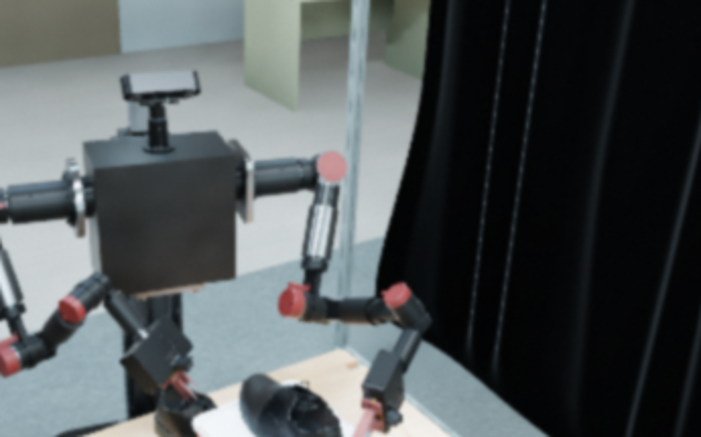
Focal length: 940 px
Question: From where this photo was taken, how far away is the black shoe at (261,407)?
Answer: 1.65 m.

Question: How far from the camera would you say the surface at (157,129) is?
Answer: 1.94 m.

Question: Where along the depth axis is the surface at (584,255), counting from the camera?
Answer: 2.80 m.

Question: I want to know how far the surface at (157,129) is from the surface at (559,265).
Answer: 1.48 m.

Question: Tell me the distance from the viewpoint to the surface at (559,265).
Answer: 2.93 m.

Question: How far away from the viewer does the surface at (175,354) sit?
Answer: 1.87 m.

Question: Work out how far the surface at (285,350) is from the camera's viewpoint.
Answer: 3.55 m.

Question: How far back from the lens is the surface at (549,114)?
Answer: 2.80 m.

